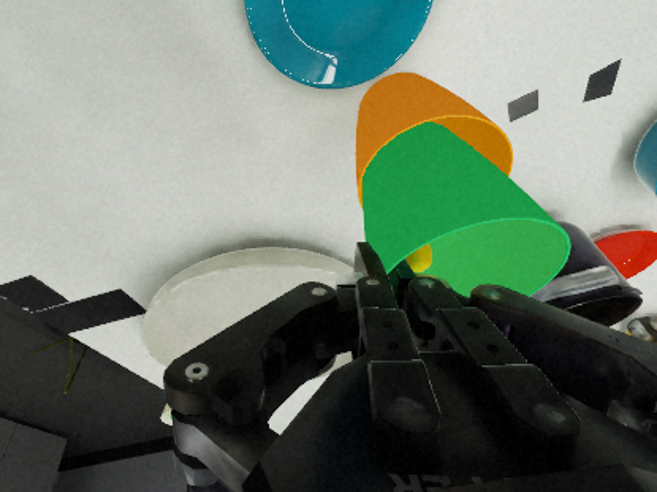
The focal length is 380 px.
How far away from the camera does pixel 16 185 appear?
25.3cm

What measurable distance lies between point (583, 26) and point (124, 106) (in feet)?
0.928

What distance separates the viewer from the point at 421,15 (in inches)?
7.93

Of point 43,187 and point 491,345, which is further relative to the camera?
point 43,187

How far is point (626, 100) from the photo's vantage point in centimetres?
28.1

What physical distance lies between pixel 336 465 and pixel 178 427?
0.037 meters

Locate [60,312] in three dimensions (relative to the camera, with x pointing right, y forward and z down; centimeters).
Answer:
(-28.3, 37.8, 6.9)

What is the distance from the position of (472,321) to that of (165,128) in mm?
222

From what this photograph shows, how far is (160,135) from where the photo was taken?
24.2cm

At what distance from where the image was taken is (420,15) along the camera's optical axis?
202 mm

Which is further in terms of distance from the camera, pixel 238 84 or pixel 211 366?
pixel 238 84

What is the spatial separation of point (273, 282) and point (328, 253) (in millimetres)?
64

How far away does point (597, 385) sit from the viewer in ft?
0.348

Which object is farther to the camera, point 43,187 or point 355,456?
point 43,187

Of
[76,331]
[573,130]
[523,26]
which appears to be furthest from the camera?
[76,331]

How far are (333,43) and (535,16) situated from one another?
11.8 cm

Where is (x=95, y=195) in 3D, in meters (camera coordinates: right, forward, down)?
(-0.180, 0.271, -0.039)

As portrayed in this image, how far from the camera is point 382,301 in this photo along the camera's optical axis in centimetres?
11.7

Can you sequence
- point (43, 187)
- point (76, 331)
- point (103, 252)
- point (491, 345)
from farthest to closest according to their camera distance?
1. point (76, 331)
2. point (103, 252)
3. point (43, 187)
4. point (491, 345)

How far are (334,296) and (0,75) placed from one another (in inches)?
9.31

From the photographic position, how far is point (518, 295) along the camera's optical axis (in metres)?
0.126

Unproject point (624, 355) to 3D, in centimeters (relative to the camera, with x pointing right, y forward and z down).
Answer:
(6.8, 10.0, 2.5)

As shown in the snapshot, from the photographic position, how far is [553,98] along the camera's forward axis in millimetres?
270
